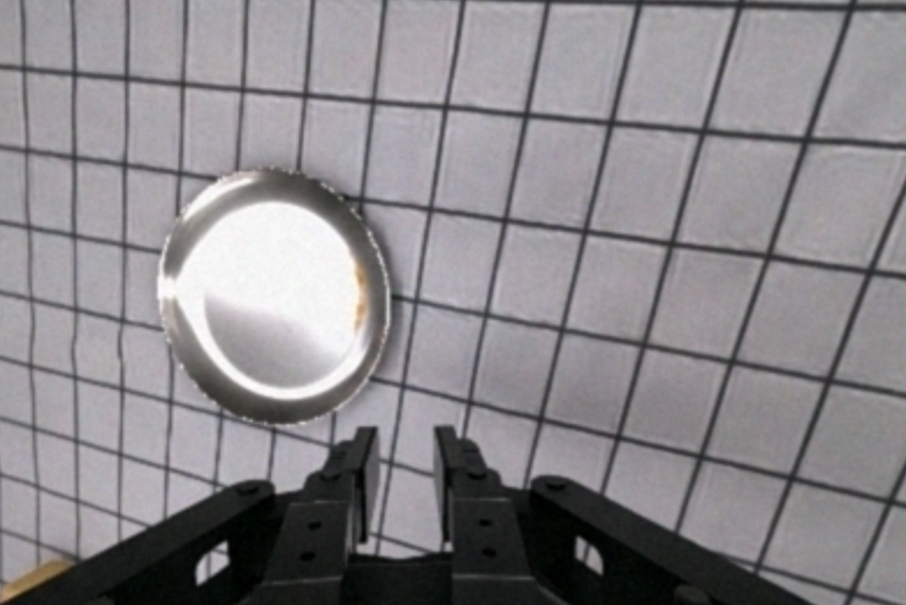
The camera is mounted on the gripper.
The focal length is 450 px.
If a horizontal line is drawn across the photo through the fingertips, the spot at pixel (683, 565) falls below it.
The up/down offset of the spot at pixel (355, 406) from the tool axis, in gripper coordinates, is 1.4 cm down.
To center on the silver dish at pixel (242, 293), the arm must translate left.
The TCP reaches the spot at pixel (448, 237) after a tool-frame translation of 2.1 cm right, 8.0 cm up and 9.2 cm forward.
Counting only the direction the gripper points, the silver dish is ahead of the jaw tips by 12.4 cm.
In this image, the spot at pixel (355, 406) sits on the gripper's left.
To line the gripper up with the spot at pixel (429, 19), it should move 1.1 cm right and 18.0 cm up.
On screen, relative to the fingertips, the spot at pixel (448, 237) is higher.
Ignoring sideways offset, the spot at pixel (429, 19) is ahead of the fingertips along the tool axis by 9.4 cm.
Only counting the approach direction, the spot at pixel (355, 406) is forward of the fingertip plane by 10.8 cm.
